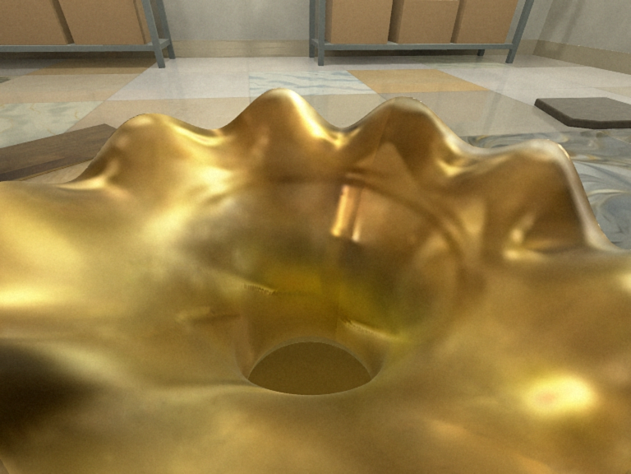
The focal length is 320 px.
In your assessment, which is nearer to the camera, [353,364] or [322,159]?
[322,159]

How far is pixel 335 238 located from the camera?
0.10 metres

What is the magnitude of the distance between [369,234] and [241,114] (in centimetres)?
5.6

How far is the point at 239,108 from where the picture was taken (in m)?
1.28

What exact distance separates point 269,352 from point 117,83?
6.378 ft

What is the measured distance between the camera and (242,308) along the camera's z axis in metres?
0.10

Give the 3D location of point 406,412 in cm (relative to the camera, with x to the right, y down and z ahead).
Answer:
(1.1, 2.1, 3.7)

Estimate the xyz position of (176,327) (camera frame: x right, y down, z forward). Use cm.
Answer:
(-2.7, 1.7, 6.1)

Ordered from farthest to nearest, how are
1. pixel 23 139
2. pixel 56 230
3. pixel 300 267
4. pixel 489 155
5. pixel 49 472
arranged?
pixel 23 139
pixel 300 267
pixel 489 155
pixel 56 230
pixel 49 472

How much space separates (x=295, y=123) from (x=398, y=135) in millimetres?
33

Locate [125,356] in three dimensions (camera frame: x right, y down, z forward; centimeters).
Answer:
(-2.5, 1.6, 4.2)

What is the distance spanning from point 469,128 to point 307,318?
1.21 metres

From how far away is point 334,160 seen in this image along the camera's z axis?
102mm

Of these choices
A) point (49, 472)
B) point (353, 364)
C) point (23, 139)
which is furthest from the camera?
point (23, 139)

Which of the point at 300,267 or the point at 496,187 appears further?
the point at 300,267

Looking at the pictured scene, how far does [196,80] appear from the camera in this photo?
5.529ft

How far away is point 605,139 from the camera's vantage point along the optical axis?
1.05 metres

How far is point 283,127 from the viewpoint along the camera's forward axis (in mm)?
101

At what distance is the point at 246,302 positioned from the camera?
0.10 metres

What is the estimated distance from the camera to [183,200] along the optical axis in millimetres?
84

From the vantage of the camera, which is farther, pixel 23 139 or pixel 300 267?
pixel 23 139

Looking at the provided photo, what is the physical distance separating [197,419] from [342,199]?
7.4 cm

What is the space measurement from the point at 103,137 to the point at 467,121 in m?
1.26
